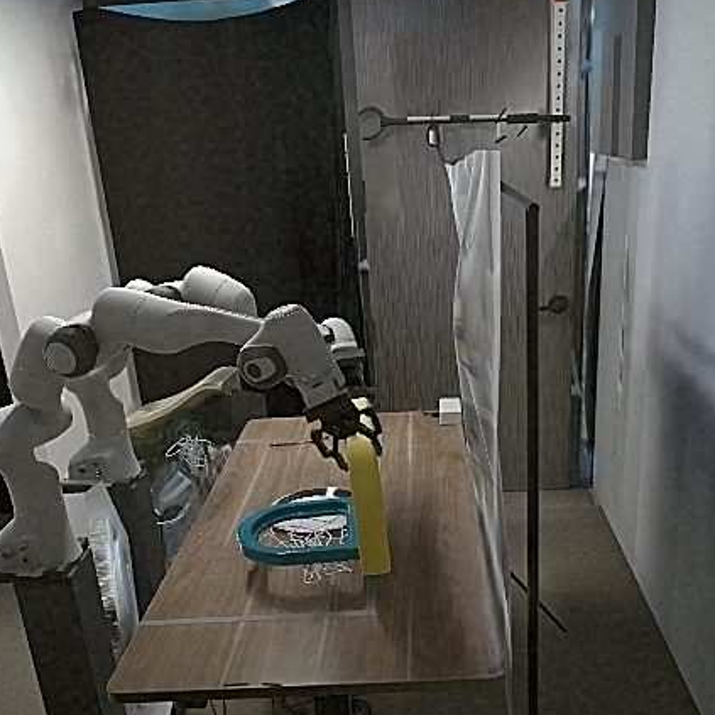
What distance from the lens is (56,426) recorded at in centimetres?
195.0

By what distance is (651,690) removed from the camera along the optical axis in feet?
8.72

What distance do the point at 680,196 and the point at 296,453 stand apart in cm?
147.1

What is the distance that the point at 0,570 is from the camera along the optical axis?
1.96 m

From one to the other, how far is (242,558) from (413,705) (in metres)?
1.08

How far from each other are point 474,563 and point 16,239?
2067 mm

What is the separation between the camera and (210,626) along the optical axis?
1.70 m

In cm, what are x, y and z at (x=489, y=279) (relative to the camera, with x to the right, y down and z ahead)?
(23.7, -13.6, 151.5)

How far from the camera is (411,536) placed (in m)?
2.01

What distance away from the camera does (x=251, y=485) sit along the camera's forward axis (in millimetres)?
2384

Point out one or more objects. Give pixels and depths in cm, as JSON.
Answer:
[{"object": "toy basketball hoop", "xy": [359, 519], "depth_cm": 165.2}]

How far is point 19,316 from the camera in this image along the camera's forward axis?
118.83 inches

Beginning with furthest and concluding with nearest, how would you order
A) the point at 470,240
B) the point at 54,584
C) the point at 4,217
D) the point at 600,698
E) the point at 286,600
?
the point at 4,217 → the point at 600,698 → the point at 54,584 → the point at 286,600 → the point at 470,240

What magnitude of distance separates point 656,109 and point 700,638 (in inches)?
70.62

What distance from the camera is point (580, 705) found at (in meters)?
2.62

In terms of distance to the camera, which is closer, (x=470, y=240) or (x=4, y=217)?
(x=470, y=240)

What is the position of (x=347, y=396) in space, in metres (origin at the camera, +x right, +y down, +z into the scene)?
(-0.018, 0.074, 1.564)

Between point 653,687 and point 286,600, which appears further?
point 653,687
